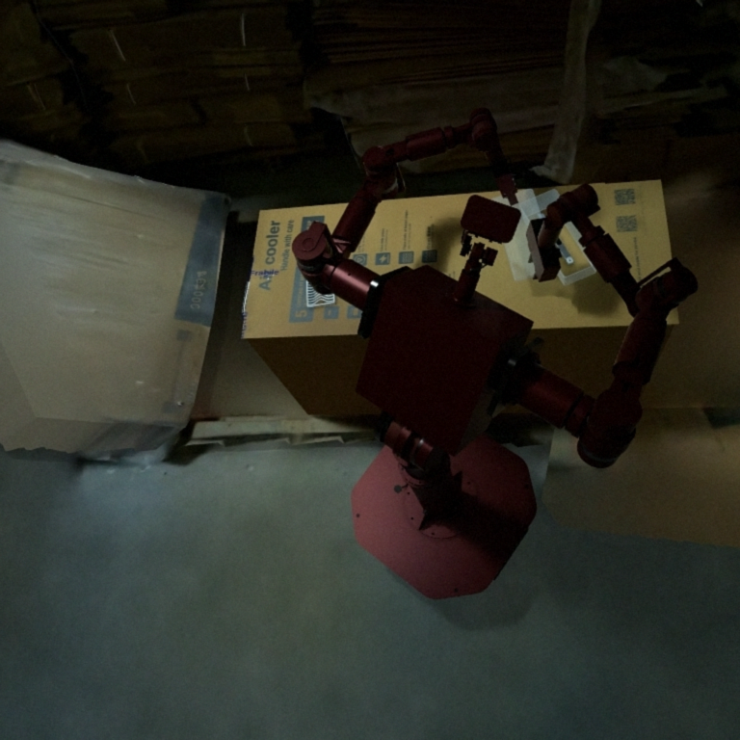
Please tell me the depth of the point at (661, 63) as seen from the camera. ~7.0 feet
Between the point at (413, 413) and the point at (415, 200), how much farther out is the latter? ~2.0 feet
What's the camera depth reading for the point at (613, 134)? ~8.1 feet
